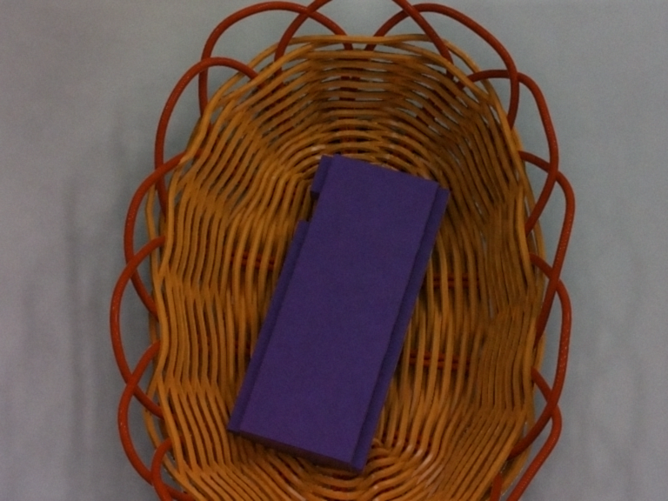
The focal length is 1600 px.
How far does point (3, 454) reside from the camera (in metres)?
0.45

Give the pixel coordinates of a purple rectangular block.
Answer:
[334, 257]

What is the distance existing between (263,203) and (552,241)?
87mm

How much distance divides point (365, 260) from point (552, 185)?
0.06m

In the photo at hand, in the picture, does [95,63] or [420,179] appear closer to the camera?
[420,179]

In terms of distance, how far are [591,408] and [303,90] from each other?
12.6cm

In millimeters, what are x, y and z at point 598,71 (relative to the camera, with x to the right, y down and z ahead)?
(83, -56, 499)

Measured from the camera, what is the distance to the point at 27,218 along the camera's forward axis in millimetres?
481

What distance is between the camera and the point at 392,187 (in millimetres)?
466

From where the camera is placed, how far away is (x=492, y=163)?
1.521ft

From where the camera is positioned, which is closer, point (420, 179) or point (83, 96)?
point (420, 179)

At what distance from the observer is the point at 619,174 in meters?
0.49

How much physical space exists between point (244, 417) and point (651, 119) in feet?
0.52

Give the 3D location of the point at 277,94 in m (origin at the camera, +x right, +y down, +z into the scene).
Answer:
(-0.017, -0.046, 0.473)

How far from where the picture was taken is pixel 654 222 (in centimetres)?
48.0

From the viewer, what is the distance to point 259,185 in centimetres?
47.6

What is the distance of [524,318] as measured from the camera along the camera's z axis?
1.447 ft

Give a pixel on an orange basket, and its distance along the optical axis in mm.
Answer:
(432,469), 446 mm
